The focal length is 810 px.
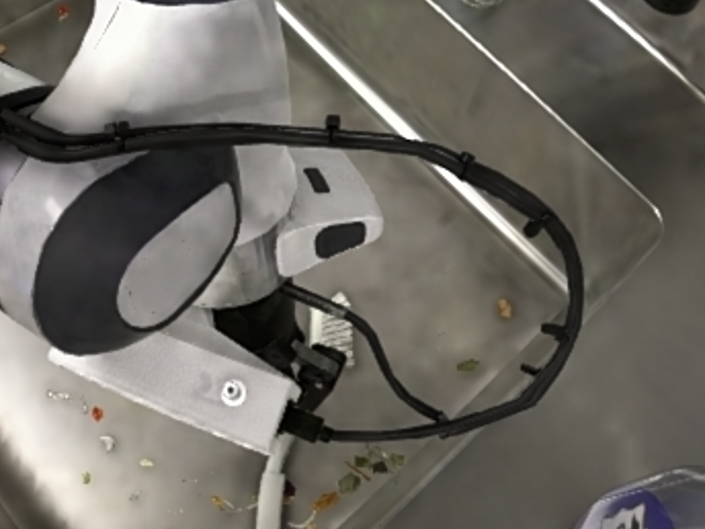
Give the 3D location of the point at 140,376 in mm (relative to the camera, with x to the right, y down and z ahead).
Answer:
(-108, 57, 399)

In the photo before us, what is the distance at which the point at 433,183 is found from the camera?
2.515 ft

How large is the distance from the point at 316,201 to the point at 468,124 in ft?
1.052

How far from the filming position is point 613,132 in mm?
615

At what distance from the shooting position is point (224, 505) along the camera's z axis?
0.619 metres

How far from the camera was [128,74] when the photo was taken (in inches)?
11.60

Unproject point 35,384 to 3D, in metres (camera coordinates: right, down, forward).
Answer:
(-0.266, 0.103, 0.639)

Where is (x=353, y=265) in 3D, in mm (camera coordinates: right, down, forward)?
(1, 1, 723)

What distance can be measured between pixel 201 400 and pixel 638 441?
0.951 ft

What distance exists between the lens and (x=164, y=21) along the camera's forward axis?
0.968ft

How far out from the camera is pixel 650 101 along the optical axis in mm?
635

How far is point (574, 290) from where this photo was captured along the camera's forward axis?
35.6 cm

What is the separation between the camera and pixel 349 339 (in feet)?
2.180

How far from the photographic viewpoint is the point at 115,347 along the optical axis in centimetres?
31.7
